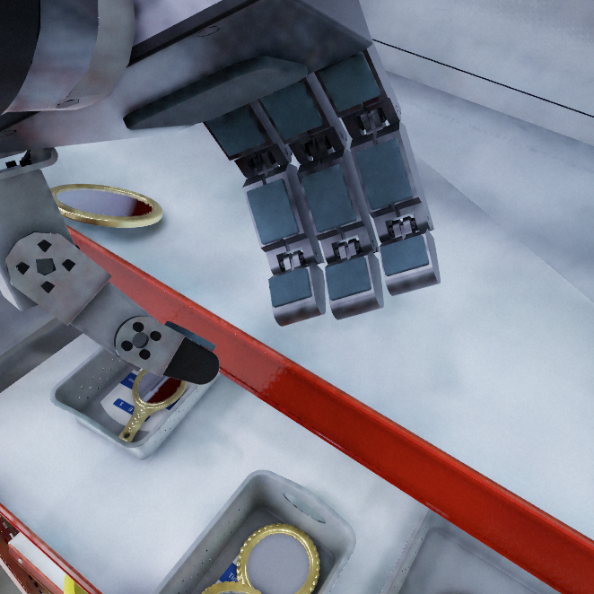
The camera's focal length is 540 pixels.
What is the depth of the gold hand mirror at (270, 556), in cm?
55.9
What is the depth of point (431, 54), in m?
0.681
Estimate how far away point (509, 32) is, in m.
0.621
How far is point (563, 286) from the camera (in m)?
0.440
